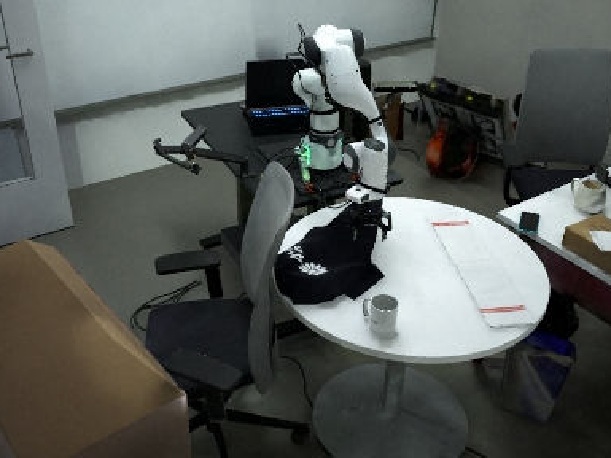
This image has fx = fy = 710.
1. Is the point at x=482, y=312 or the tall cardboard box at x=66, y=395 the nearer one?
A: the point at x=482, y=312 B: the tall cardboard box at x=66, y=395
B
2. How far does the camera sit from the white mug at x=384, y=310?
A: 1.18 m B: 2.03 m C: 0.69 m
B
3. From where this photo was taken, how far away is the office chair at x=204, y=358?
A: 7.23 m B: 13.29 m C: 3.93 m D: 2.14 m
D
